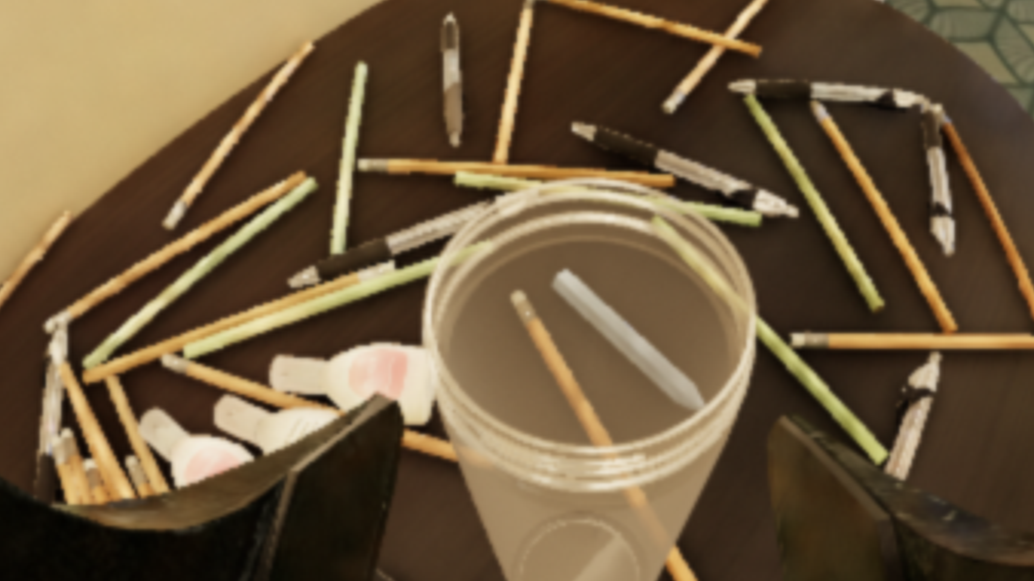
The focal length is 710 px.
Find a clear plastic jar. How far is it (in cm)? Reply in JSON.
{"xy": [619, 279], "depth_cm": 15.2}
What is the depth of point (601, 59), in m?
0.475
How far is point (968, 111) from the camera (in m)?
0.457
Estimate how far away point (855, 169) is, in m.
0.406
